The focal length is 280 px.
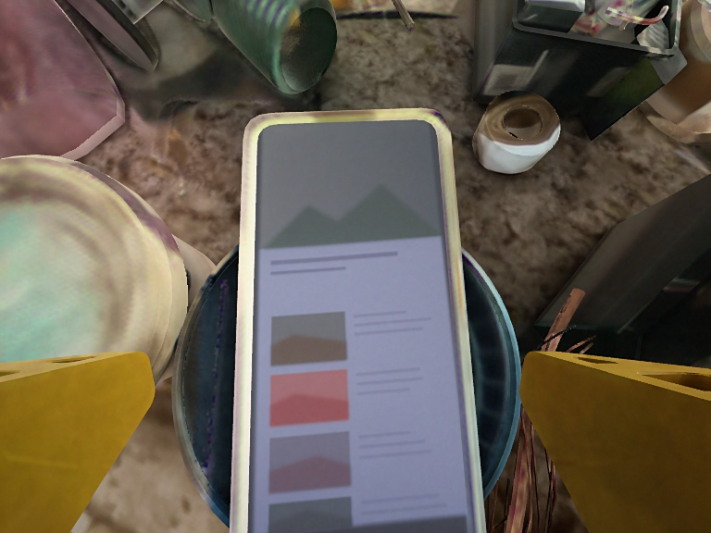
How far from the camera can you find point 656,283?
0.132 meters

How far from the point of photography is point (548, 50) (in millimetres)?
180

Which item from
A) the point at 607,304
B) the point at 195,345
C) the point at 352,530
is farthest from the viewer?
the point at 607,304

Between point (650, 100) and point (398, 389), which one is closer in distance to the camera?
point (398, 389)

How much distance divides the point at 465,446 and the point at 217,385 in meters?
0.090

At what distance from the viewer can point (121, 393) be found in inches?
2.46

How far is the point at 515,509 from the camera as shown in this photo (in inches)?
4.75

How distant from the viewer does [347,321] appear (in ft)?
0.315

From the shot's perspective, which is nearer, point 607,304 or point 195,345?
point 195,345

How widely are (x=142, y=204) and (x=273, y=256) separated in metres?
0.073

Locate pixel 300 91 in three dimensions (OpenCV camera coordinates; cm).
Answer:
(-4.3, -13.7, 21.8)

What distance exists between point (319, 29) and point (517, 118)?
6.14 inches

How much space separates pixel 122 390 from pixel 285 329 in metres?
0.043

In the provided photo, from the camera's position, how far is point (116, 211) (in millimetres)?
116

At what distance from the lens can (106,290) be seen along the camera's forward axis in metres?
0.110

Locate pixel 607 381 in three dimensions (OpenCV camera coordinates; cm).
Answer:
(4.3, 1.9, 4.7)

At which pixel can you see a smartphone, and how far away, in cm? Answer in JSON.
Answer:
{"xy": [338, 285], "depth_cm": 9.8}

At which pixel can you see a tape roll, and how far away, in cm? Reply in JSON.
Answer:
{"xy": [508, 159], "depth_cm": 19.6}

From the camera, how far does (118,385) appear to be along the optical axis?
62mm
